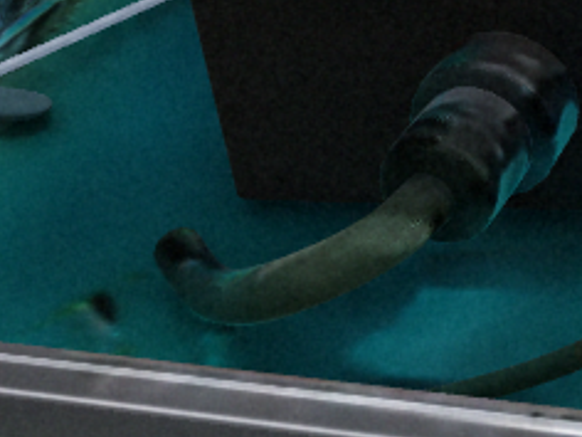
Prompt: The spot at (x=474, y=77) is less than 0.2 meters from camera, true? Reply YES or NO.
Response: NO.

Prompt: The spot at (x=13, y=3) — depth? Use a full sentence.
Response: The spot at (x=13, y=3) has a depth from the camera of 0.490 meters.

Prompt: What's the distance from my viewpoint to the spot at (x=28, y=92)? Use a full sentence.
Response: Along the camera's viewing axis, the spot at (x=28, y=92) is 0.445 meters out.

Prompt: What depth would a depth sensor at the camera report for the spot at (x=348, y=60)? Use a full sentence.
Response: Along the camera's viewing axis, the spot at (x=348, y=60) is 0.356 meters out.

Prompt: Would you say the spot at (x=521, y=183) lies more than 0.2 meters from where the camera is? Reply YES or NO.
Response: YES.

